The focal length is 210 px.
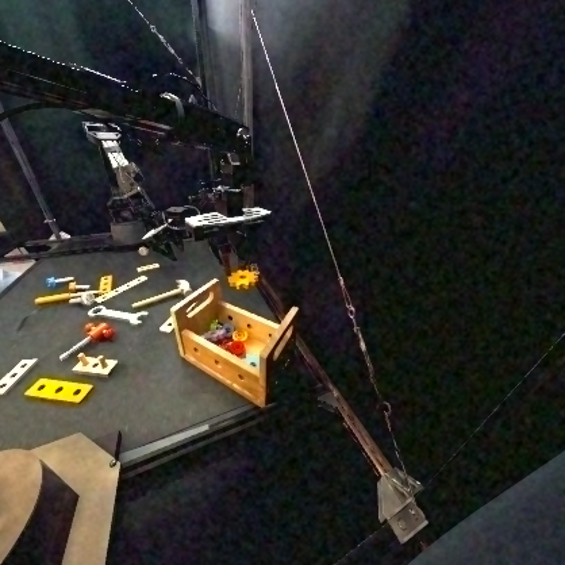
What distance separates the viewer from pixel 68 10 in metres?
0.55

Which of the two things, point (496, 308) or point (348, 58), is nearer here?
point (496, 308)

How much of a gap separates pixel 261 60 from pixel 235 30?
0.703 feet

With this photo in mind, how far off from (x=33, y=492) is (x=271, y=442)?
265 mm

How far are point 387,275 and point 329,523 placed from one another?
30.2cm

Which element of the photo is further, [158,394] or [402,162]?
[158,394]

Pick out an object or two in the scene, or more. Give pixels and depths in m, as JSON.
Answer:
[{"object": "short strip", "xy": [16, 371], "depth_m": 0.377}, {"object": "wooden toolbox", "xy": [242, 373], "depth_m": 0.370}]

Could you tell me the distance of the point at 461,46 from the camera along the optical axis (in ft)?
0.50

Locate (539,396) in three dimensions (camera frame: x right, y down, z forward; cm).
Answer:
(15.8, 6.8, 16.0)

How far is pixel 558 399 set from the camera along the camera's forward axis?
148mm

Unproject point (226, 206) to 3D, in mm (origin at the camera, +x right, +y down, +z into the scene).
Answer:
(-94, -127, 321)

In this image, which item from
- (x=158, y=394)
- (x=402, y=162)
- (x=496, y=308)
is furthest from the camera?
(x=158, y=394)

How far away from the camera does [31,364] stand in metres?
0.39

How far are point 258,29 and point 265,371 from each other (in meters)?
0.65

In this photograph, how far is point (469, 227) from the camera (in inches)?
7.21

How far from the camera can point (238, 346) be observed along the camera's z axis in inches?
18.10

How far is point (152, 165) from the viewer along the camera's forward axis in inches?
35.83

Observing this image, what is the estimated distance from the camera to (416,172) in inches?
8.02
